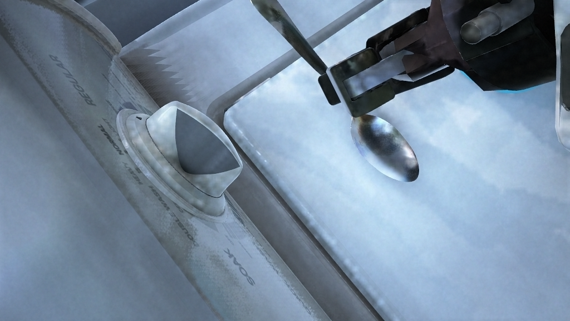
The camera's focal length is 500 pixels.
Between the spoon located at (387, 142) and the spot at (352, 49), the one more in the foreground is the spoon located at (387, 142).
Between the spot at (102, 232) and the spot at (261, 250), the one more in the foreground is the spot at (102, 232).
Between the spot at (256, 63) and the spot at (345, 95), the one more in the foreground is the spot at (345, 95).
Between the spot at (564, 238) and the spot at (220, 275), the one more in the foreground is the spot at (220, 275).
